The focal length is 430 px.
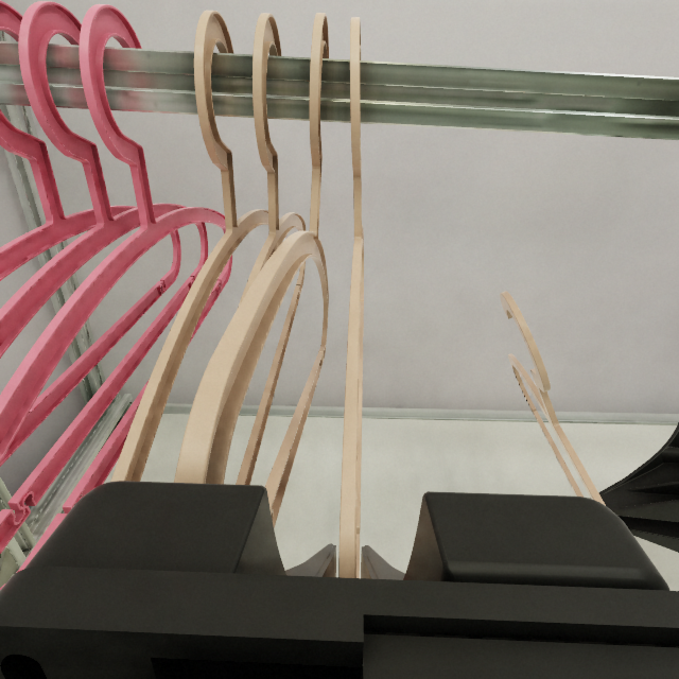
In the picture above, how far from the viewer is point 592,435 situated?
74.9cm

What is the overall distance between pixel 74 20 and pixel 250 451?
0.880ft

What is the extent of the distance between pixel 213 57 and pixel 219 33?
2.9 cm

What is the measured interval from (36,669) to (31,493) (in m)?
0.236

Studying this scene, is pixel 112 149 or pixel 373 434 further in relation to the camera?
pixel 373 434

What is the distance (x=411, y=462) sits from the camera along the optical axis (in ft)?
2.218

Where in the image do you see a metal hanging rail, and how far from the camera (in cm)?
(596, 112), 24.8 cm

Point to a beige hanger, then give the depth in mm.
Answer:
[216,261], 264 mm

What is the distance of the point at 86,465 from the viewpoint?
60.6 cm

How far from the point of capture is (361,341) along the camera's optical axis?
0.373 metres

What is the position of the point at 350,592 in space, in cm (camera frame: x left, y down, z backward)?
(-0.1, 2.0, -3.4)

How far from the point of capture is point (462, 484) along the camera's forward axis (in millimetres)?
641

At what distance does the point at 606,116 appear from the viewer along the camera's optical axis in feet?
0.789

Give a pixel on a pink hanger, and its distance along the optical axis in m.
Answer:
(44,177), 0.278 m

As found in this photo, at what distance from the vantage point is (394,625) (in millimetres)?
33

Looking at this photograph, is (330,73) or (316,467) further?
(316,467)

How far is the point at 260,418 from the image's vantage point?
0.275 m

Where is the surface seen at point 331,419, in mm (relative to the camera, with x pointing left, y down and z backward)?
(14, 140, -756)

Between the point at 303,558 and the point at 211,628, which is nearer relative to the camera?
the point at 211,628

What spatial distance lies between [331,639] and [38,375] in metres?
0.206
